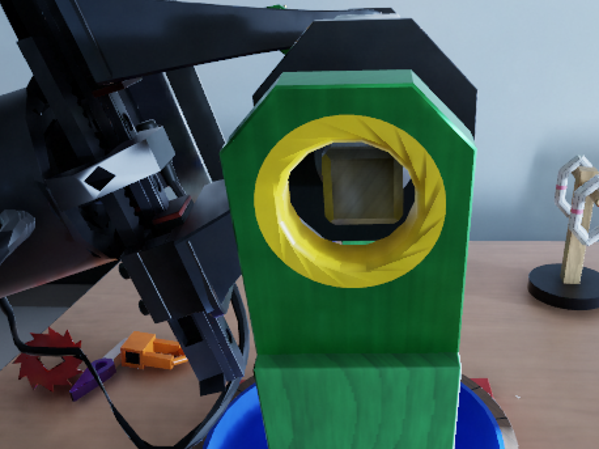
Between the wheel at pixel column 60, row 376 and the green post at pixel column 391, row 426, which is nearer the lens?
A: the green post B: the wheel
A
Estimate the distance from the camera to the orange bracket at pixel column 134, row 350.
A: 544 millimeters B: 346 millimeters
B
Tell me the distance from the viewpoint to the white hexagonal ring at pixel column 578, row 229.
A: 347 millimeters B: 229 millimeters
A
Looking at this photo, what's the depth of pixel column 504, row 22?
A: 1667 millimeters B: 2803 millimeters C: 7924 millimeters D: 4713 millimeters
A
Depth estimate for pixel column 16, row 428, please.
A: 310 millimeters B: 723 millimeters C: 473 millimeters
A
